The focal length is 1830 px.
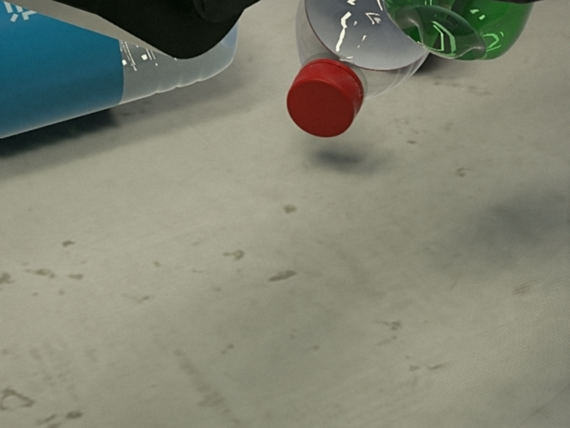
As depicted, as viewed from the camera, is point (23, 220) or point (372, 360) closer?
point (372, 360)

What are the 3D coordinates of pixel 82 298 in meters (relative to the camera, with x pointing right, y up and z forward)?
(-0.081, -0.034, 0.728)

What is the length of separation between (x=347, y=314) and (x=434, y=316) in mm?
34

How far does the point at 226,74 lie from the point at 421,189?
0.127m

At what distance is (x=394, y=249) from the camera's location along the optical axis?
74.7cm

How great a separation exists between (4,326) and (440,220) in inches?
7.29

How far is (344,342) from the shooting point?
702 mm

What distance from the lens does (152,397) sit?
68.1cm

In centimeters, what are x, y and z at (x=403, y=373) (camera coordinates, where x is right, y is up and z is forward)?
(4.5, -6.0, 68.7)

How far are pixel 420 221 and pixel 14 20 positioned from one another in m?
0.191

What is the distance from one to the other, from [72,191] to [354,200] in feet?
0.399

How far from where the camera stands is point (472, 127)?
81.4 centimetres

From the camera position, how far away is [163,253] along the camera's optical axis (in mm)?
750

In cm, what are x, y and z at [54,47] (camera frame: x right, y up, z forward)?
(-9.8, 7.1, 77.7)

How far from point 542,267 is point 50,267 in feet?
0.655

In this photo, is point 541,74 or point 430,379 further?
point 541,74

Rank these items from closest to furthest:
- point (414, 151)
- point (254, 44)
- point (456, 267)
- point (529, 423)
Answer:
point (529, 423) → point (456, 267) → point (414, 151) → point (254, 44)

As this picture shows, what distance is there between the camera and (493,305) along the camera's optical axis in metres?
0.717

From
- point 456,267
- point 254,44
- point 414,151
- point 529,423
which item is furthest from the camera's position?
point 254,44

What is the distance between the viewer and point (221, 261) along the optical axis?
29.28 inches

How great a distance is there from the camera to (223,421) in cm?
66.9

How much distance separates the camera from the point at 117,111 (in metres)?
0.834

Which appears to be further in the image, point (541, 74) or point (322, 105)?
point (541, 74)
